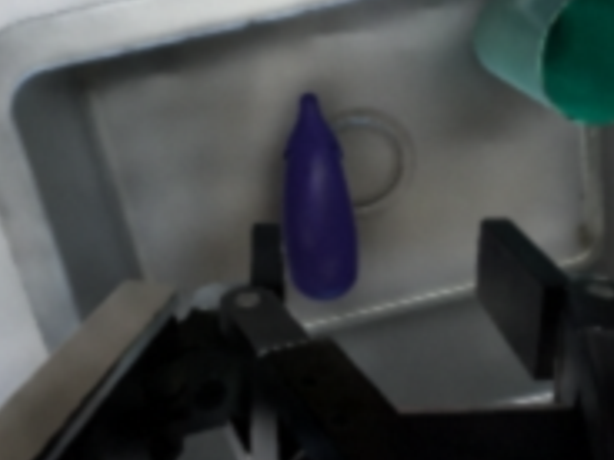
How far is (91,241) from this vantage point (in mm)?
247

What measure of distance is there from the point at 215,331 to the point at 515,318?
2.61 inches

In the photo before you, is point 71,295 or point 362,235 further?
point 362,235

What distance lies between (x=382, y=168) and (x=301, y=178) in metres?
0.047

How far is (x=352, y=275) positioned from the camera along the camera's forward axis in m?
0.286

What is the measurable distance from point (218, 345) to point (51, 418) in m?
0.038

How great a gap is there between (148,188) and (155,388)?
179 mm

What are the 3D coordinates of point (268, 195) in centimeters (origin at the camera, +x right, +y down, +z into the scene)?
(-1.7, -1.6, 29.3)

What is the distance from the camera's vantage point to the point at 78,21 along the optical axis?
18.8 cm

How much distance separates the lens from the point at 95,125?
268mm

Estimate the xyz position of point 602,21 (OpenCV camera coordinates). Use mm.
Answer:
(110, -79, 255)

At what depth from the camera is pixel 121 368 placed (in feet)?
0.327

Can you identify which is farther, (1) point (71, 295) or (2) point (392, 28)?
(2) point (392, 28)

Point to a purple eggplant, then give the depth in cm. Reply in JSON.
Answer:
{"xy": [315, 211], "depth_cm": 26.9}

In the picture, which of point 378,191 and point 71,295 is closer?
point 71,295

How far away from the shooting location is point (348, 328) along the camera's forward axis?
0.318m

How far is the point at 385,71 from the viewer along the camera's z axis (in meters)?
0.279

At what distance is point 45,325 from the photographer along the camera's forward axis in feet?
0.738
